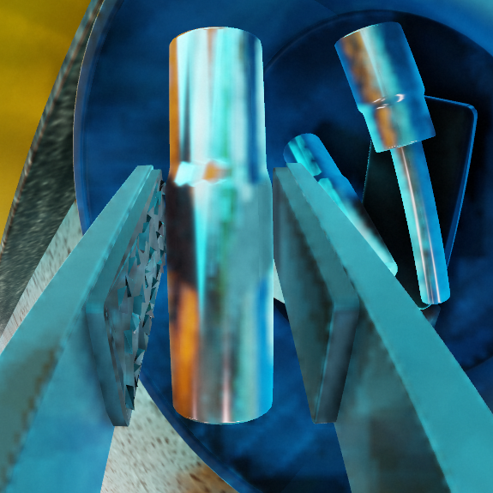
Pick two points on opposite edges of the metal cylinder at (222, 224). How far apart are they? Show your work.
Physical span ~ 2.2 cm
Opposite edges: (165, 226), (272, 224)
Apparent span = sqrt((272 - 165)**2 + (226 - 224)**2) = 107 px
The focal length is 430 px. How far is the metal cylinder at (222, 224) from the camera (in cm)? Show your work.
Depth = focal length * physical span / apparent span = 430 * 2.2 / 107 = 8.8 cm
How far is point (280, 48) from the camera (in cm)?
19.5
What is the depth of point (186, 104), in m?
0.083
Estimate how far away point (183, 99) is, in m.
0.083
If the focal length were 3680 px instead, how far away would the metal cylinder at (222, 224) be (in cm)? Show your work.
Depth = focal length * physical span / apparent span = 3680 * 2.2 / 107 = 75.7 cm
